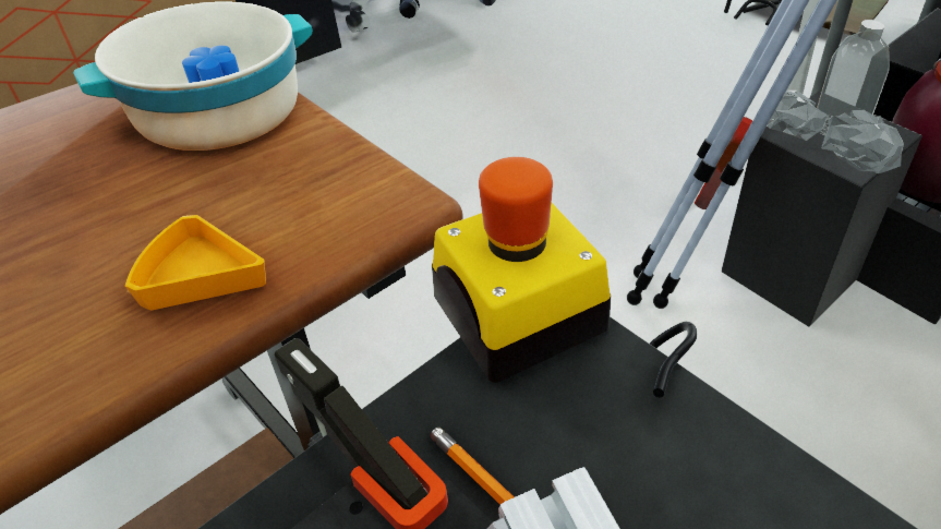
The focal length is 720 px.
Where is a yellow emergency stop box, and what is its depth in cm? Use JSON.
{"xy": [540, 286], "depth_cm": 37.5}
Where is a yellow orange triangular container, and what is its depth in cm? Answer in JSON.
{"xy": [187, 269], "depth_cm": 42.7}
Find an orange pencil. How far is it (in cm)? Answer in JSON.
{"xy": [461, 457], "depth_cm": 35.3}
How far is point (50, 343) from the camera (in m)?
0.388
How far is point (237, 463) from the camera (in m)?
1.053
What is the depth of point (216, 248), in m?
0.442
